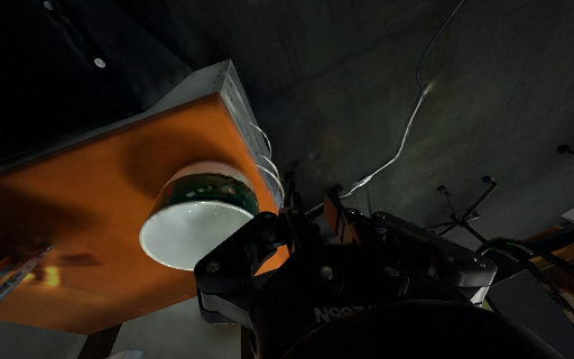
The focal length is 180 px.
Does the spot at pixel (100,238) lie farther from the camera than the spot at pixel (67,31)? Answer yes or no.
yes

camera to the spot at pixel (309,185) distance pls
Answer in cm. Roughly is fine.
110 centimetres

Depth check: is the spot at pixel (508,138) in front of the spot at pixel (11,128) from the camera's point of view? Answer yes or no.
no

Does the spot at pixel (222,131) or the spot at pixel (58,337) sit farther from the camera?
the spot at pixel (58,337)

